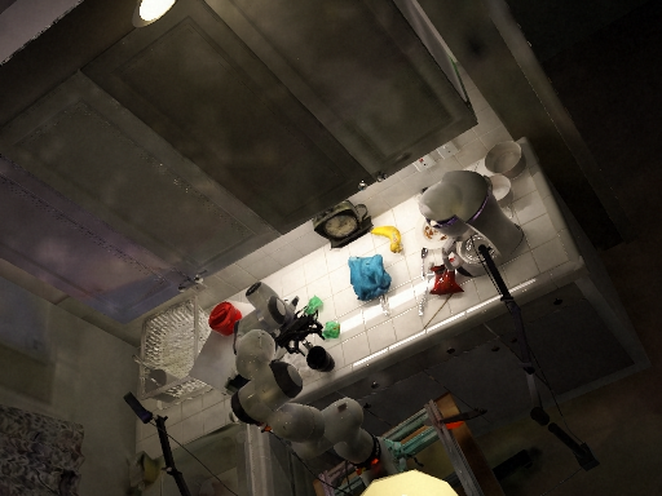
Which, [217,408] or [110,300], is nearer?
[110,300]

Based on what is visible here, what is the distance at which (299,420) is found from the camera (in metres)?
2.159

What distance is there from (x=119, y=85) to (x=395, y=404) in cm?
165.4

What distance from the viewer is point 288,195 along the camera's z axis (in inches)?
97.29

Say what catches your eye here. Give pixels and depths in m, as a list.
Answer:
- cabinet door (380, 52): 2.093 m
- white dish rack (177, 339): 3.369 m
- kitchen appliance (472, 207): 2.414 m
- black container (321, 357): 2.863 m
- blue cloth (369, 275): 2.911 m

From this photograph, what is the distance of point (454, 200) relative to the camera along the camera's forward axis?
2.444 meters

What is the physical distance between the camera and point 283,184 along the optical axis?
2.428 m

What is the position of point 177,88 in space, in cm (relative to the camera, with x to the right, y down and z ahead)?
(-41.9, -43.6, 208.8)

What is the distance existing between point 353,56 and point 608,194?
1.552 meters

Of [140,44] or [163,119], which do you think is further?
[163,119]

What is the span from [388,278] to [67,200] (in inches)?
45.73

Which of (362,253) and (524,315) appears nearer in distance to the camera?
(524,315)

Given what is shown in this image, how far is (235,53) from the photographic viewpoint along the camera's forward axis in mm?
2031

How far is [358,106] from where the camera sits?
2224mm

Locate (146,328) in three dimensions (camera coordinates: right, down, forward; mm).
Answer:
(-806, 353, 3342)

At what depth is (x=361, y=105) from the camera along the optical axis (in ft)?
7.289

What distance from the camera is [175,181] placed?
2.347m

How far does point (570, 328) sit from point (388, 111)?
1110 mm
